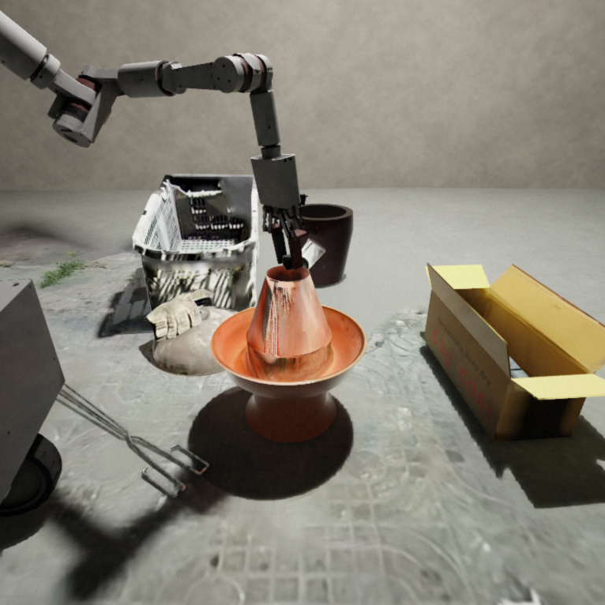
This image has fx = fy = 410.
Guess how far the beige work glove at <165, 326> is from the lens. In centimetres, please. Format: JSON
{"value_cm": 110.4}
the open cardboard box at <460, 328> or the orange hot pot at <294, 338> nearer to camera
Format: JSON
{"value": "orange hot pot"}
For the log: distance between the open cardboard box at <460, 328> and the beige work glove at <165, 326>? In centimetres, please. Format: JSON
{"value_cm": 75.7}
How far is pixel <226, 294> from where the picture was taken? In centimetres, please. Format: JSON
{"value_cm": 129.6}
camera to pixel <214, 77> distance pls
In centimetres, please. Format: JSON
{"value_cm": 58.8}
